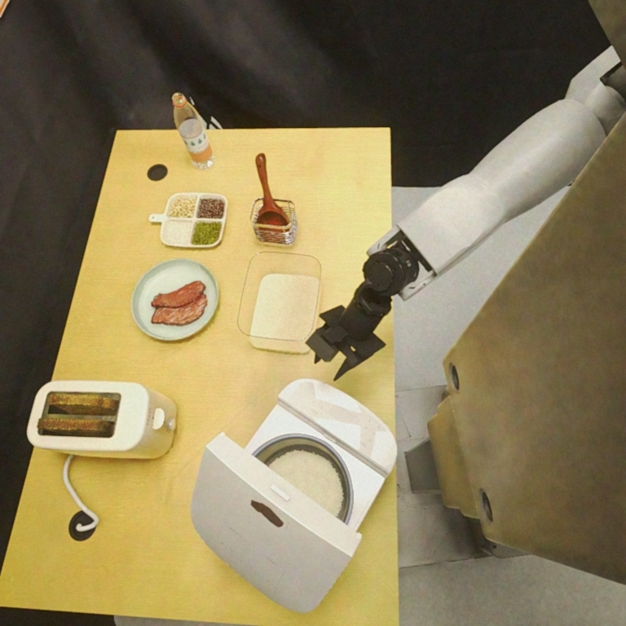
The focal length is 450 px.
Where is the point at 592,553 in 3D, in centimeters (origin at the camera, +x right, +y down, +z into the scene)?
(14.7, 12.7, 23.9)

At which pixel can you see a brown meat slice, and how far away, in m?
(190, 295), 1.082 m

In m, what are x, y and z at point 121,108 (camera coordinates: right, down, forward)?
(-0.558, -0.596, 1.324)

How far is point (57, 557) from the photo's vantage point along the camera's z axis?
0.910 meters

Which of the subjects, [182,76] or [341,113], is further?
[341,113]

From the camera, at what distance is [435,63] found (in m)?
1.469

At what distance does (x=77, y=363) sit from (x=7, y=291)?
0.716ft

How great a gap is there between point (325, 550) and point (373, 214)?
82.0cm

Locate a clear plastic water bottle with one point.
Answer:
[196, 139]

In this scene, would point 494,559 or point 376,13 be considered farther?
point 494,559

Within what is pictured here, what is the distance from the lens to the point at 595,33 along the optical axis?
1342mm

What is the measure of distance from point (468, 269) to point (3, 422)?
5.433 feet

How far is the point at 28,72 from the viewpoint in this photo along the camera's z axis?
1040mm

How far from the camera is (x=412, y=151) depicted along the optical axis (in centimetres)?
183.5

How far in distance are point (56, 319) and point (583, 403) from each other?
4.103ft

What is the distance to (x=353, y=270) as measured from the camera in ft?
3.623

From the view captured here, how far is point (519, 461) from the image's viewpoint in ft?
1.046

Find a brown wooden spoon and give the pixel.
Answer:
(271, 214)

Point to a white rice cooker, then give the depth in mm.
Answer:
[236, 526], 643 mm

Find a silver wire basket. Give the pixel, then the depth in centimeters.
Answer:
(290, 242), 112.9 centimeters

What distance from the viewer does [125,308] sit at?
110.5cm

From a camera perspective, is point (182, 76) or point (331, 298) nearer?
point (331, 298)

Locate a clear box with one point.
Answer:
(297,265)
